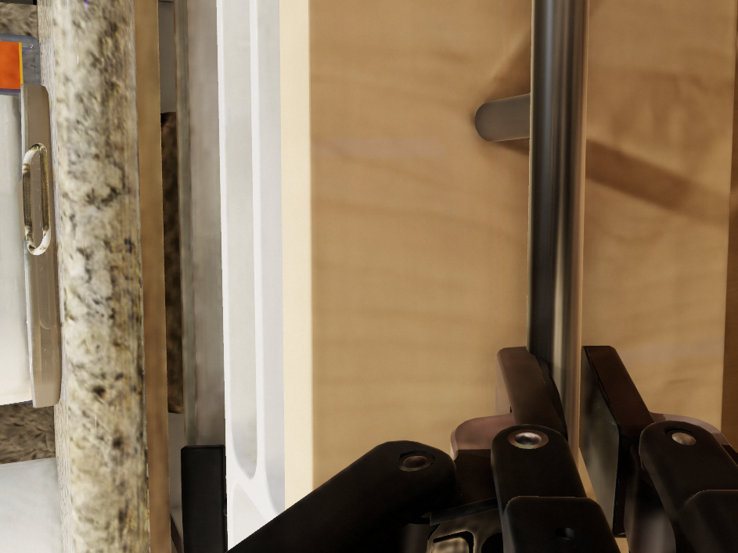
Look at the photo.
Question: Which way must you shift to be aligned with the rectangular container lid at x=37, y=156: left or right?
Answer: Left

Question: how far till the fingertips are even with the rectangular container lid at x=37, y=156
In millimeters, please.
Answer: About 309 mm

